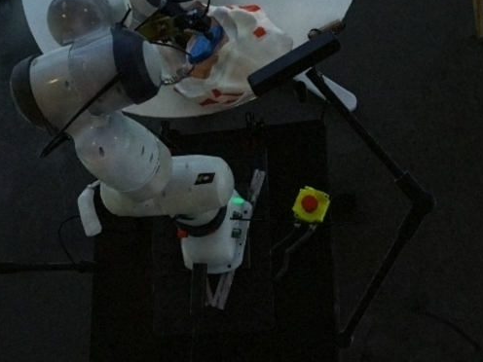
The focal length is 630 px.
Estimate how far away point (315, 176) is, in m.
1.528
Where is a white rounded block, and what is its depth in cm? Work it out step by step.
Location: (92, 202)
Edges: (86, 186), (100, 232)
Size in pixels = sqrt((100 - 86)^2 + (232 - 186)^2) = 48 px
Physical size: about 11.0 cm
Depth = focal length * physical size / size in pixels = 630 * 11.0 / 48 = 144.4 cm
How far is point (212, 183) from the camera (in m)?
1.132
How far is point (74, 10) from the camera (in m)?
0.909
